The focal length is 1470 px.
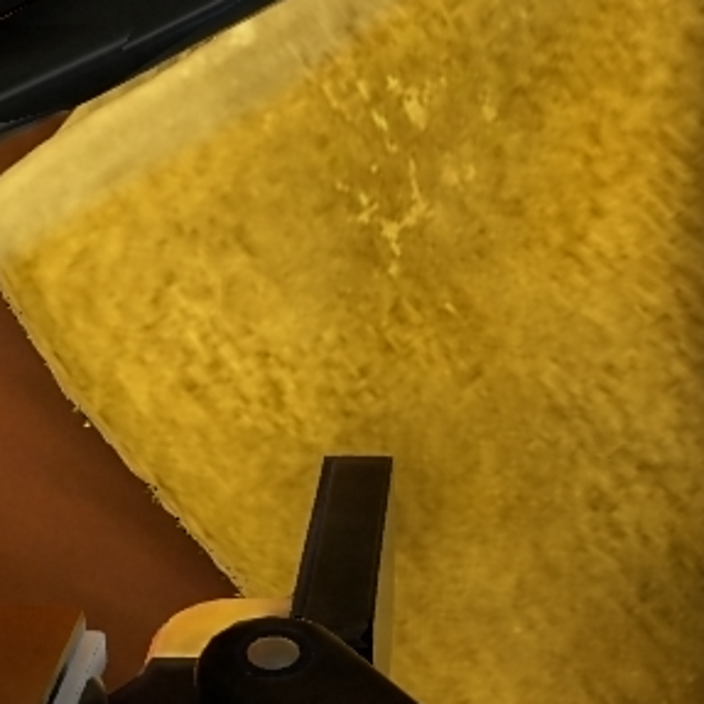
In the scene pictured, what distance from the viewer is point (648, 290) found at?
0.549 feet

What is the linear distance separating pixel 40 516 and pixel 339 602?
8.8cm

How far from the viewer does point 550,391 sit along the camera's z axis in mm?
169

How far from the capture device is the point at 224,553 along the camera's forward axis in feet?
0.574

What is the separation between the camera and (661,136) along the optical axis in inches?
6.63

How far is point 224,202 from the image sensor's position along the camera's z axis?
16.5 cm

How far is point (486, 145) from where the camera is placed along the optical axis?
0.175 metres

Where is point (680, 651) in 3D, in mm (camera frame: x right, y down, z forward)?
(39, 35, 169)

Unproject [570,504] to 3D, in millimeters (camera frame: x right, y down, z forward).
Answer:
(25, 17, 167)

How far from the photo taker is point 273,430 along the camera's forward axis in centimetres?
16.7

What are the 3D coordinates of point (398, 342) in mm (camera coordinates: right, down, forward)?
(5, -1, 169)

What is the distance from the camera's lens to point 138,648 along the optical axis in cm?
20.2

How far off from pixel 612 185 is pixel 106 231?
0.189 feet

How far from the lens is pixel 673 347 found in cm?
16.6
